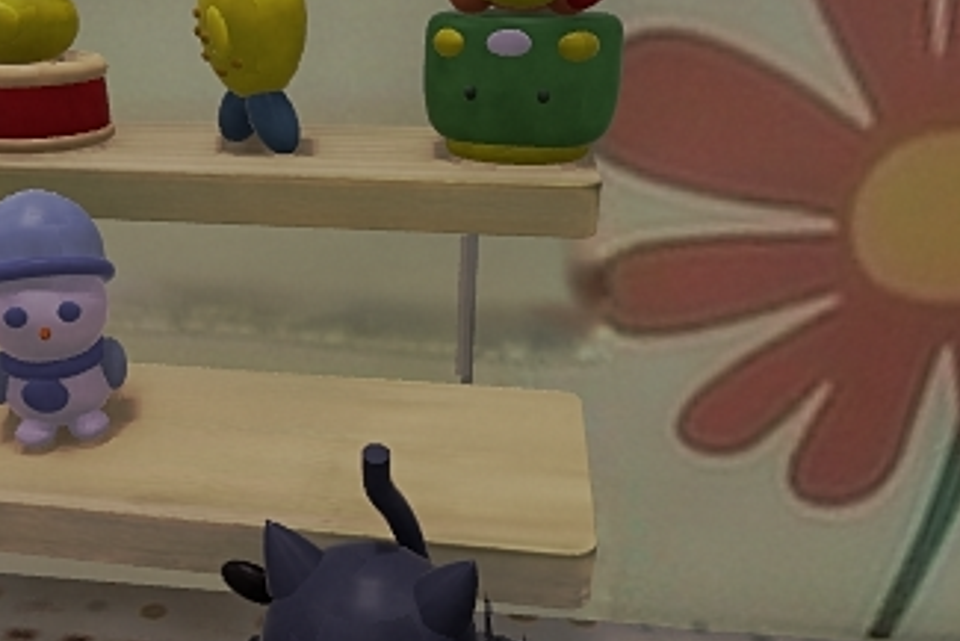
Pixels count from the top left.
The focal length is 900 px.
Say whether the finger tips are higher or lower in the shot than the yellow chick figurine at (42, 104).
Lower.

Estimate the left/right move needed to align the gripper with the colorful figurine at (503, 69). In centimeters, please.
2.6 centimeters to the right.

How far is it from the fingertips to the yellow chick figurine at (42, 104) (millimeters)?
134 millimeters.

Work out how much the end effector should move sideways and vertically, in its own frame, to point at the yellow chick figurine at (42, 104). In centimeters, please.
7.0 centimeters to the left and 8.2 centimeters up.

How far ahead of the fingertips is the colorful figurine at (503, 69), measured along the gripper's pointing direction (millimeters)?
60 millimeters.

